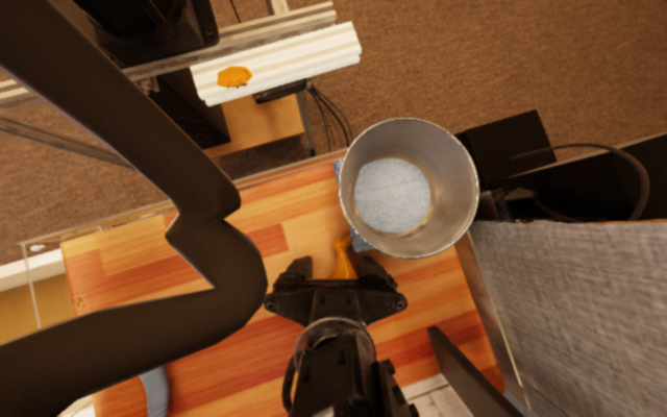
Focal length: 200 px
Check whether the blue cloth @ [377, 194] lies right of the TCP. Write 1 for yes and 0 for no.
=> 1
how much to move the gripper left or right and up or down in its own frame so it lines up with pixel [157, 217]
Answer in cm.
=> Shift 18.3cm left and 5.0cm up.
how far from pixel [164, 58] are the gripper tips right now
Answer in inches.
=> About 12.0in.
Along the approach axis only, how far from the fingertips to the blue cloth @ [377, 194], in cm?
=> 0.7cm forward.
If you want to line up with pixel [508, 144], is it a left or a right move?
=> It's right for pixel [508, 144].
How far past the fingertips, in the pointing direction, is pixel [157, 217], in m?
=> 0.006m forward.
